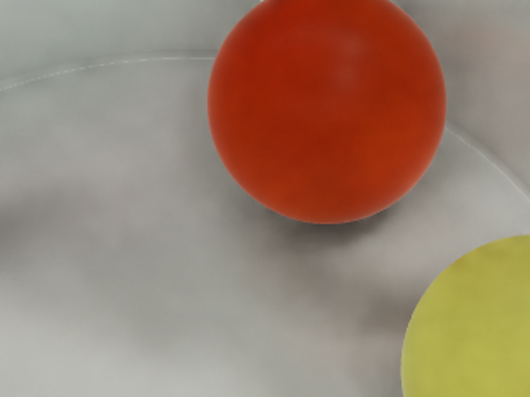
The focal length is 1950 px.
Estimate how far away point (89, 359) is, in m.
0.32
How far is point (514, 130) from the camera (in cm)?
33.8
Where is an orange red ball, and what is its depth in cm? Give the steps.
Pixel: (371, 88)
Opposite edges: (207, 112), (446, 112)
Size in the image = 446 - 207 = 239 px
Actual size ≈ 3.9 cm
Distance from the camera = focal length × actual size / size in the image = 1950 × 3.9 / 239 = 31.8 cm
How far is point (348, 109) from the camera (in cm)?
30.4
